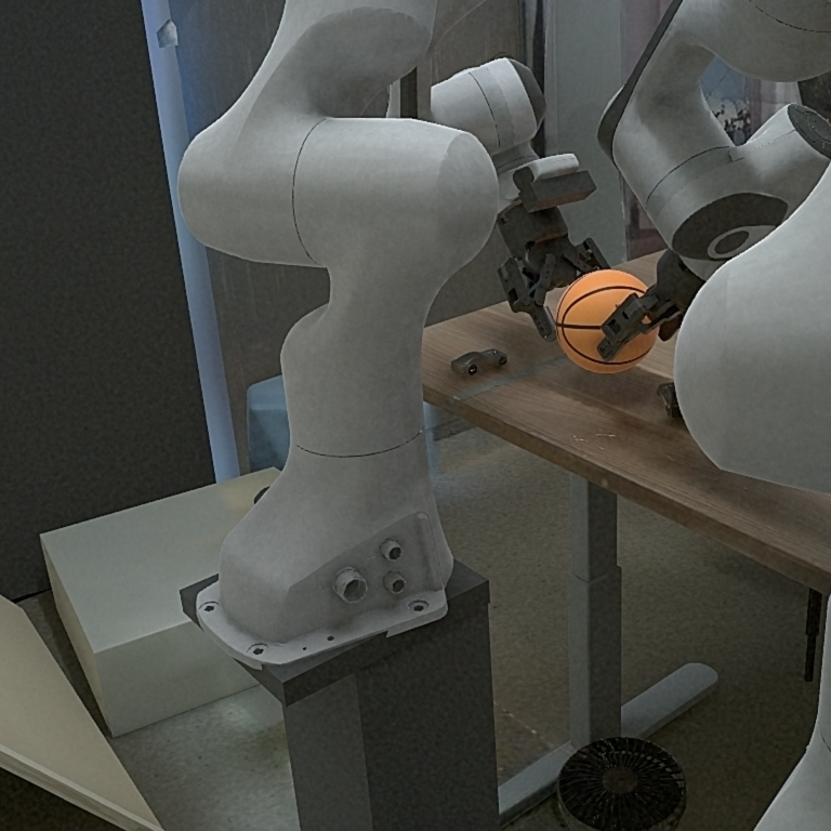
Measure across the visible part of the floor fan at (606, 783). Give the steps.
Physical span ≈ 20.8 cm
Edges: (556, 783), (687, 783)
Span in the image = 687 - 556 = 131 px
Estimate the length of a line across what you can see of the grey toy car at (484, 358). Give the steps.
Physical span ≈ 7.5 cm
Edges: (451, 370), (505, 352)
Span in the image = √((505 - 451)² + (370 - 352)²) = 57 px
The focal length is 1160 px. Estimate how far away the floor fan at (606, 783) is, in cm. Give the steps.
Distance = focal length · physical span / span in the image = 1160 · 20.8 / 131 = 184.2 cm
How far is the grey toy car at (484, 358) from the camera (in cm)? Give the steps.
Distance = focal length · physical span / span in the image = 1160 · 7.5 / 57 = 152.6 cm
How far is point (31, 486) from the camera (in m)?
2.544
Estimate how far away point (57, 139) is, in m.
2.357
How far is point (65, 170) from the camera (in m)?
2.385
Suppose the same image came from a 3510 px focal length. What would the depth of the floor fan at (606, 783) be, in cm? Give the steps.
Distance = focal length · physical span / span in the image = 3510 · 20.8 / 131 = 557.3 cm
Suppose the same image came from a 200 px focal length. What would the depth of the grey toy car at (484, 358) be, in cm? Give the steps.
Distance = focal length · physical span / span in the image = 200 · 7.5 / 57 = 26.3 cm
